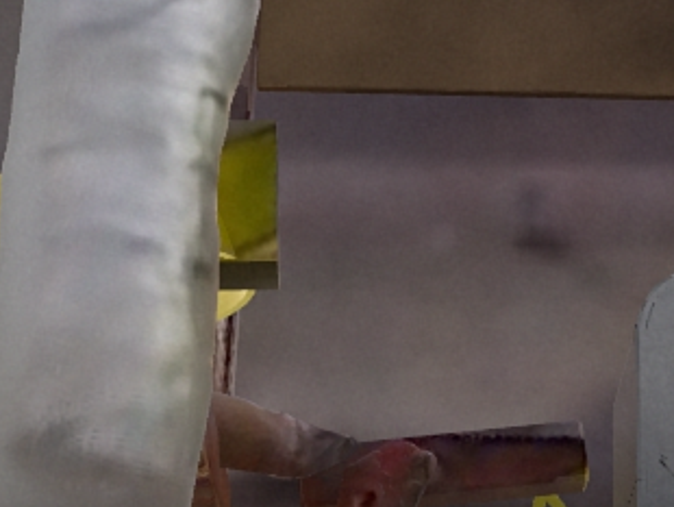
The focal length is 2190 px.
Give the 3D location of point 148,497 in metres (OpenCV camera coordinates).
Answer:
(-0.072, 0.093, 0.839)

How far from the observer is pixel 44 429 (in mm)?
842

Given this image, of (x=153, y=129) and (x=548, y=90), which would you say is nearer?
(x=153, y=129)

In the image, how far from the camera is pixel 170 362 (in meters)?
0.857

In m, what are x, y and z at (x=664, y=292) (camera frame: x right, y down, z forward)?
(0.221, 0.026, 1.486)

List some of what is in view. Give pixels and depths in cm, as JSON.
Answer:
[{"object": "wrapped cylinder", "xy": [140, 268], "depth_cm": 86.8}]

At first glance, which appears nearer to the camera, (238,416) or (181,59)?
(181,59)

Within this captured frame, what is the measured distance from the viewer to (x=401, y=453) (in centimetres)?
156.8

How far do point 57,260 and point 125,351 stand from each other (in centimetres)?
4.8

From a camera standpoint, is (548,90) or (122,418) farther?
(548,90)

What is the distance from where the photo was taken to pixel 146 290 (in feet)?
2.837

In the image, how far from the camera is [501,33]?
5.575 ft

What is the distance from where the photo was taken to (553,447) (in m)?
1.590

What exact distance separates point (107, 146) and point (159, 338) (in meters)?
0.083

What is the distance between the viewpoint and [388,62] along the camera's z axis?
1693mm

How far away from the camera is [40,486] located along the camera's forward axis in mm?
834

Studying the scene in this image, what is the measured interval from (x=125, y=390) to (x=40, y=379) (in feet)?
0.110

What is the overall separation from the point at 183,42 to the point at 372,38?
80.5cm
